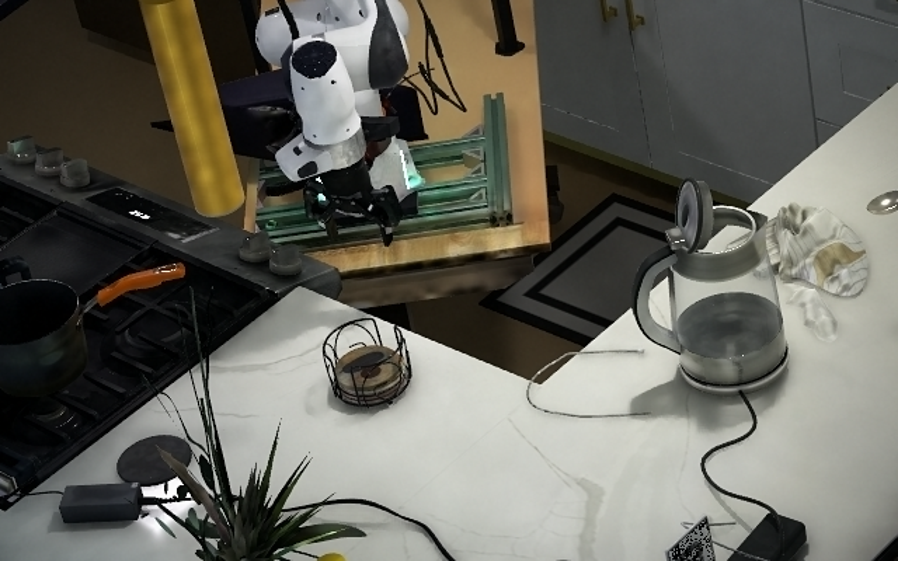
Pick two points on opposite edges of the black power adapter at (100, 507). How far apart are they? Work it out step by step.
Actual size ≈ 5.5 cm
Opposite edges: (100, 484), (101, 521)
Size in the image = √((101 − 100)² + (521 − 484)²) = 37 px
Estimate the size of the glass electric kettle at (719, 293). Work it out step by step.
Actual size ≈ 25.2 cm
Opposite edges: (682, 367), (761, 213)
Size in the image = √((761 − 682)² + (367 − 213)²) = 173 px
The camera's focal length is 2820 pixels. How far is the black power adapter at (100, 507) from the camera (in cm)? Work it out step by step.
Depth = focal length × actual size / size in the image = 2820 × 5.5 / 37 = 419.2 cm
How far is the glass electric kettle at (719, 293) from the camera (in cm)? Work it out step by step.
Depth = focal length × actual size / size in the image = 2820 × 25.2 / 173 = 410.8 cm
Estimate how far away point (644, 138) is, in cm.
589.3
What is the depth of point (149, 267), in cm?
453.4
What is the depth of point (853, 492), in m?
3.809
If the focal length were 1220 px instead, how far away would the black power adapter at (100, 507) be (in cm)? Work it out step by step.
Depth = focal length × actual size / size in the image = 1220 × 5.5 / 37 = 181.4 cm
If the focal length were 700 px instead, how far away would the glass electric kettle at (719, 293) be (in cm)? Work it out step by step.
Depth = focal length × actual size / size in the image = 700 × 25.2 / 173 = 102.0 cm
